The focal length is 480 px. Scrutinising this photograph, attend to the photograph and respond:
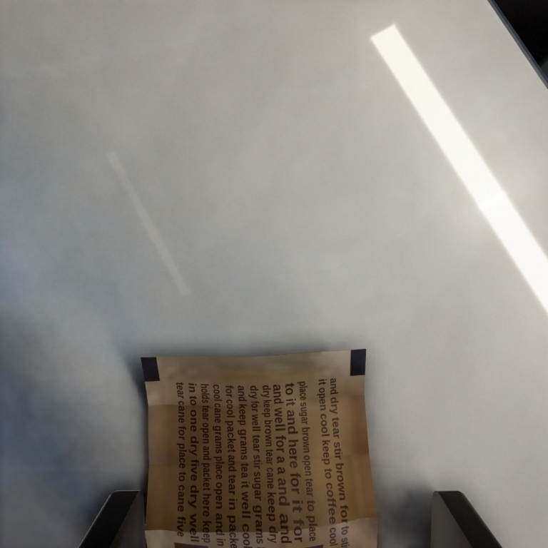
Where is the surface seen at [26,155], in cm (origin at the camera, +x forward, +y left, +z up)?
(12.5, 6.4, 3.0)

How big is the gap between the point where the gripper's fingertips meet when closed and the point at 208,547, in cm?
2.1

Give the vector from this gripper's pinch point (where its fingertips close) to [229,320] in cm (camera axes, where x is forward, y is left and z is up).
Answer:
(0.2, 1.4, 4.7)

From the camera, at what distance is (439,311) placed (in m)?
0.12

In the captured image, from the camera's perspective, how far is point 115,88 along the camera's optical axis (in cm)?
12.7

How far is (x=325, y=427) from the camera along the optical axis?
4.38 inches

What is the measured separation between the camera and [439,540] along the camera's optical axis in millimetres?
105

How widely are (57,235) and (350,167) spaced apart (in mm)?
77

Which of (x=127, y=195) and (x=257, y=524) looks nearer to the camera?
(x=257, y=524)

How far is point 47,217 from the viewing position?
12.3 centimetres

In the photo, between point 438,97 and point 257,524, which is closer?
point 257,524

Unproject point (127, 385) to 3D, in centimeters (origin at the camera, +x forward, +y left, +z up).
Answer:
(11.7, 3.6, -2.7)

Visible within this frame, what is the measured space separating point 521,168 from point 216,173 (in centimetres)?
7.9

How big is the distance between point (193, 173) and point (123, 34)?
0.04m

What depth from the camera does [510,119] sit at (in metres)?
0.13

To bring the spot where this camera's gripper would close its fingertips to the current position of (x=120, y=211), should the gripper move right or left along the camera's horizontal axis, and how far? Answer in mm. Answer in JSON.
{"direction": "left", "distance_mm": 42}

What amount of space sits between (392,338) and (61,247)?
0.282 ft

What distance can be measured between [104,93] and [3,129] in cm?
2.8

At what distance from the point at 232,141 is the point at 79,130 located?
0.131ft

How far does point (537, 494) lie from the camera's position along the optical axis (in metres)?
0.12

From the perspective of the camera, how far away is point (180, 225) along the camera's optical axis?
12.3 cm

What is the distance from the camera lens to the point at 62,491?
114 millimetres

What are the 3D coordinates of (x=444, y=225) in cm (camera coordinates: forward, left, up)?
(12.4, -4.4, 1.2)
